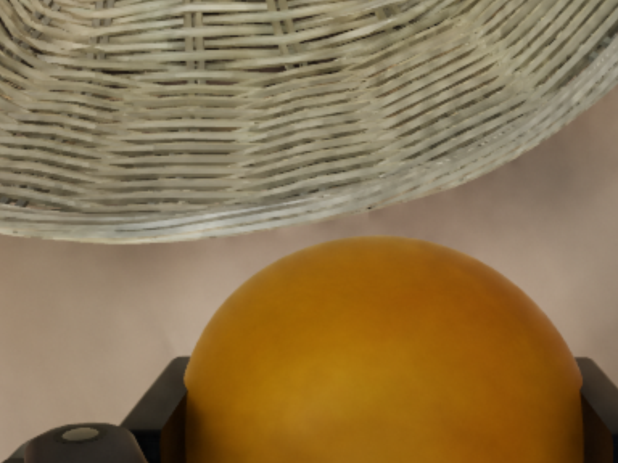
### Is point x=462, y=349 in excess of 8.7 in from the lens?
A. Yes B. No
B.

### what is distance of point x=47, y=320 to the camera
A. 6.9 in B. 10.7 in
B.

### In the actual world, point x=462, y=349 is how far from the pale yellow basket at x=416, y=105?
A. 2.2 in B. 4.9 in
B.

